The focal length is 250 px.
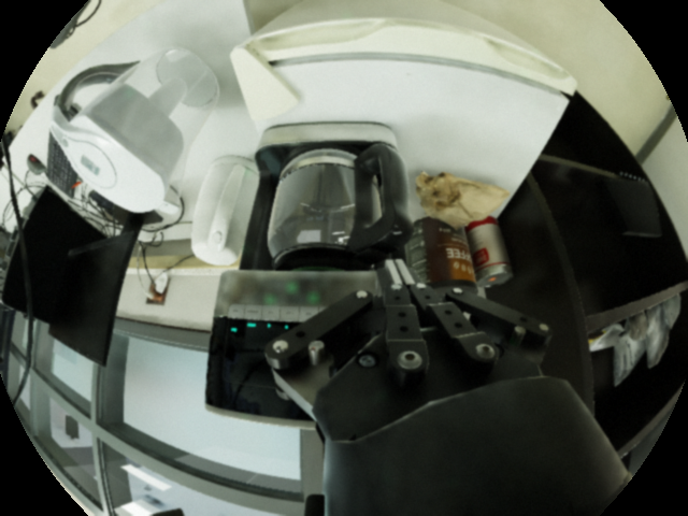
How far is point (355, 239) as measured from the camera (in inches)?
9.86

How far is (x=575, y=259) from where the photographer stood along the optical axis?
0.624 meters

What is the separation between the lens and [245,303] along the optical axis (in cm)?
20.4

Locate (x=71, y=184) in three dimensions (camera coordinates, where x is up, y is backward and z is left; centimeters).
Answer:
(24.8, -44.9, 91.6)

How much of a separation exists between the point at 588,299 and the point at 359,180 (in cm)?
89.6

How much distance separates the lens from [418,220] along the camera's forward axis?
52.7cm

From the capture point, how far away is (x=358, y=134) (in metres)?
0.299

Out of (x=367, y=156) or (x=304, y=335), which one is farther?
(x=367, y=156)

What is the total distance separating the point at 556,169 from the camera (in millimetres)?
494

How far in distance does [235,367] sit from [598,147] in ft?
5.237

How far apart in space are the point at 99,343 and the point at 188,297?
0.435 meters

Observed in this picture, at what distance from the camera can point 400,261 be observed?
0.160m

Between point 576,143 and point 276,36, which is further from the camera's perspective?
point 576,143

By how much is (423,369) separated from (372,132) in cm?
31.0

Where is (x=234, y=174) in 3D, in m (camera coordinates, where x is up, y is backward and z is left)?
(0.173, -0.466, 0.227)

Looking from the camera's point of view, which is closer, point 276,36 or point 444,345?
point 444,345

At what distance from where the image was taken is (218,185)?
18.79 inches

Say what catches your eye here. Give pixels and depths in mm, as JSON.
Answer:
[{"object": "glass coffee pot", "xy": [315, 183], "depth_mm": 270}, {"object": "water filter pitcher", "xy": [146, 100], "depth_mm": 203}, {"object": "computer monitor", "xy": [89, 290], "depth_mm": 424}, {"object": "crumpled bag", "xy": [475, 203], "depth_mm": 380}, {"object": "off-white panel", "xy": [280, 44], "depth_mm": 222}]
